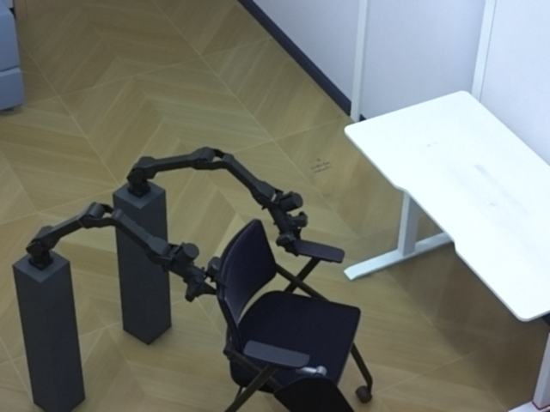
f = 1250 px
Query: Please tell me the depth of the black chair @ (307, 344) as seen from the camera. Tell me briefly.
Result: Its depth is about 4.41 m.
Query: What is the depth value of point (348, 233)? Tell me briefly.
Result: Point (348, 233) sits about 5.59 m away.
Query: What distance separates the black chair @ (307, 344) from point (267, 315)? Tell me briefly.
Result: Around 0.20 m.
